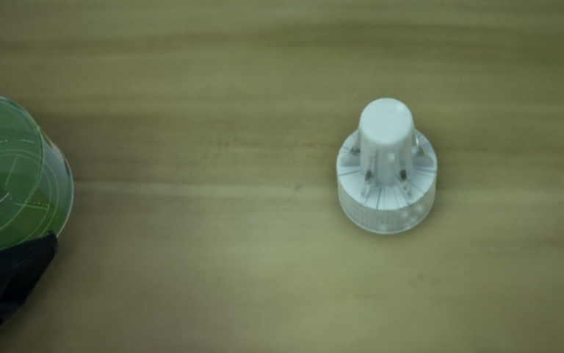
viewer distance to the point at column 45, row 136 - 23cm
the point at column 213, row 274 range from camera - 24cm
depth at the point at column 58, row 341 - 23cm
the point at column 537, row 7 distance from viewpoint - 26cm
3D dist the point at column 451, row 146 to the point at column 58, row 341 - 13cm
